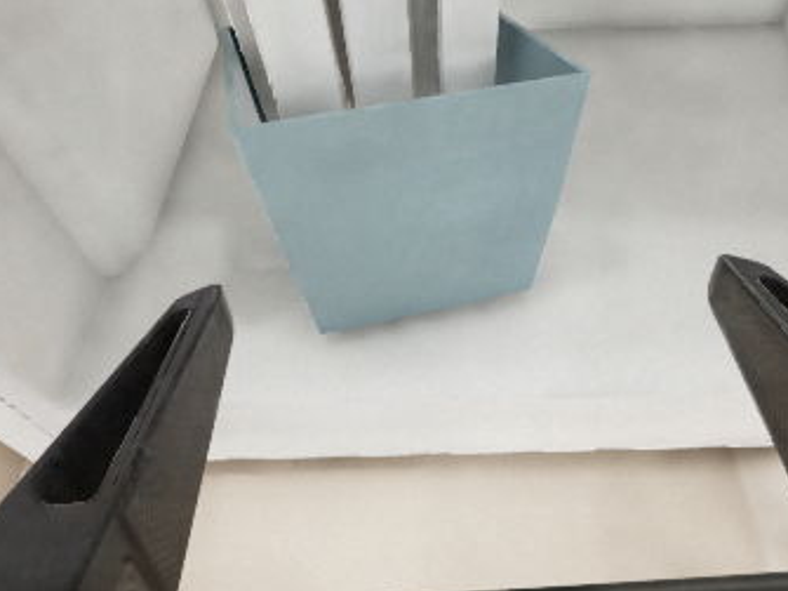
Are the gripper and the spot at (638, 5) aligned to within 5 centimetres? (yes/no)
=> No
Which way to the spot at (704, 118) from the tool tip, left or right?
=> right
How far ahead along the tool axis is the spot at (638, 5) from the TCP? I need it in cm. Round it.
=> 22
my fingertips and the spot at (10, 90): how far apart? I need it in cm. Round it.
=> 14
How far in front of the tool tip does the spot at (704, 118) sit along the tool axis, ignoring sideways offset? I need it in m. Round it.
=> 0.15
